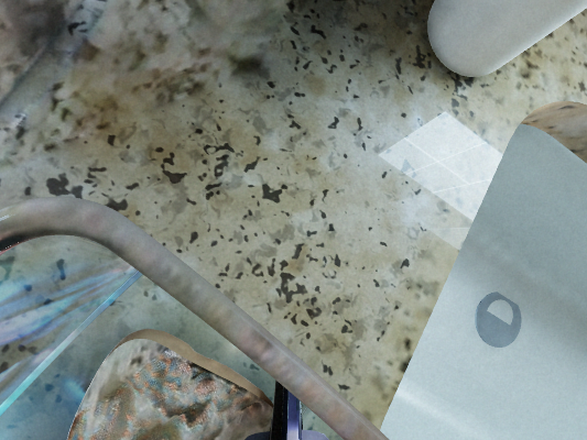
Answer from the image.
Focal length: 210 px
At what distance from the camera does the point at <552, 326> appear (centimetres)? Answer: 45.0
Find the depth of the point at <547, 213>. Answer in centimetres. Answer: 30.5
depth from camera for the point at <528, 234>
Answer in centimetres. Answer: 36.1
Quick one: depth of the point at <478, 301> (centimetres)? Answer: 42.5
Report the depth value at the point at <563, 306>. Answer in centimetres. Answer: 45.4
